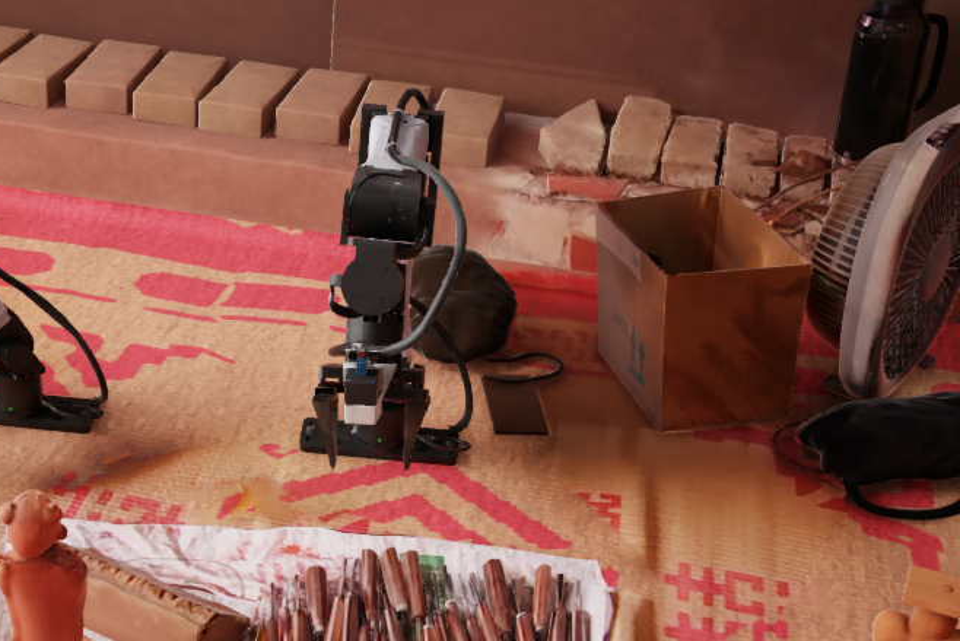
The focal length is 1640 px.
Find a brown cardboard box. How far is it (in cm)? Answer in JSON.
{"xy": [708, 361], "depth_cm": 211.6}
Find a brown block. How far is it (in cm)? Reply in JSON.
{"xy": [167, 618], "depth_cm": 165.7}
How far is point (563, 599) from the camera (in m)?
1.828
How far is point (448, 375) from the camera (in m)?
2.249
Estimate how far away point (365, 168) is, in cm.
163.7
